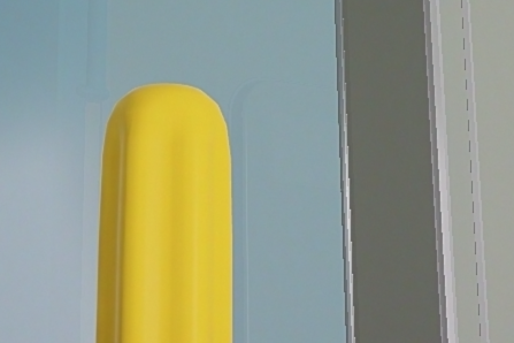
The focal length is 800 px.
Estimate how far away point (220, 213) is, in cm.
11.0
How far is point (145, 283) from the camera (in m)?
0.103
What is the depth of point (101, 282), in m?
0.109
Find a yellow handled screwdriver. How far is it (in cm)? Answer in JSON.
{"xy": [144, 167], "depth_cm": 10.6}
